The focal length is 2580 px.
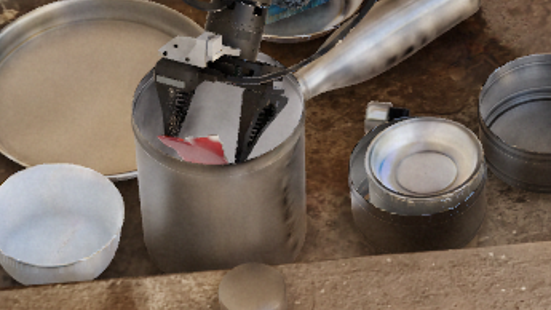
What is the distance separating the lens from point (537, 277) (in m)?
2.49

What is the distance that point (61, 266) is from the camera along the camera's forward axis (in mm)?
2562

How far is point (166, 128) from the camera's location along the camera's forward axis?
253.6 centimetres

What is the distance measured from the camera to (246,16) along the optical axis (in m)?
2.50

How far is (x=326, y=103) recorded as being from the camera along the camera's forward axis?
2786mm

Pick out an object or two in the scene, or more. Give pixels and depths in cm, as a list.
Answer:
- small steel dish (447, 160): 263.2 cm
- stainless steel container (547, 149): 271.2 cm
- small steel lid (253, 301): 245.6 cm
- white bowl (50, 203): 268.5 cm

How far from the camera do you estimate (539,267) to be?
2497 millimetres

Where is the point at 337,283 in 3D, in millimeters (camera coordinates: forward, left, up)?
(2499, -60, -124)

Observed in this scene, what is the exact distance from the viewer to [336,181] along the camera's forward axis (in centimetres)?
270.4

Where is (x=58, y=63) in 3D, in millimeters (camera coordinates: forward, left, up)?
(2846, 240, 102)

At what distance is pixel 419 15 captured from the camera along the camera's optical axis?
9.130 ft
